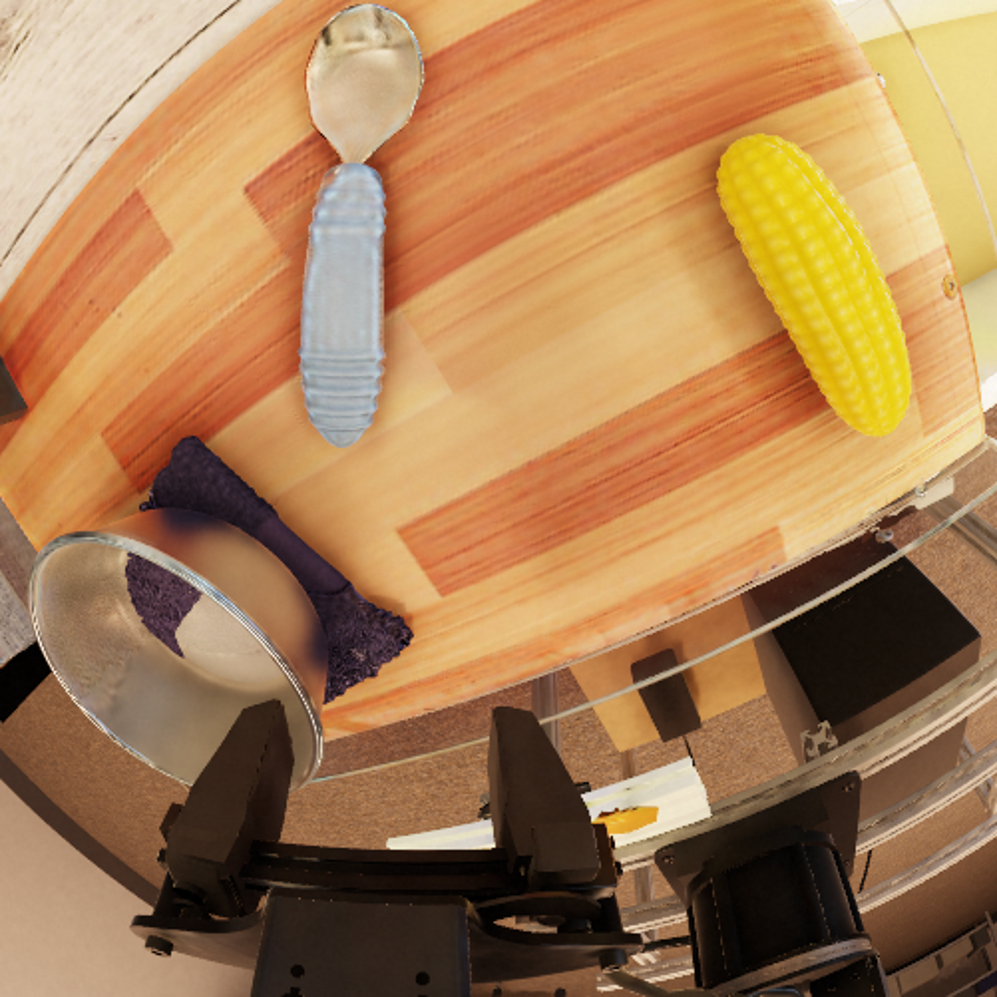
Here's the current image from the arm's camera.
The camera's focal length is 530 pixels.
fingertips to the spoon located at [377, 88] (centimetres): 17.8
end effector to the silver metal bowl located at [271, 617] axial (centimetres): 2.3
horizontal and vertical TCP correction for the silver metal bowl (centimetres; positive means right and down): (-3.4, -2.4)
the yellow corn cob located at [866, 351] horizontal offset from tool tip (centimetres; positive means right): +11.8
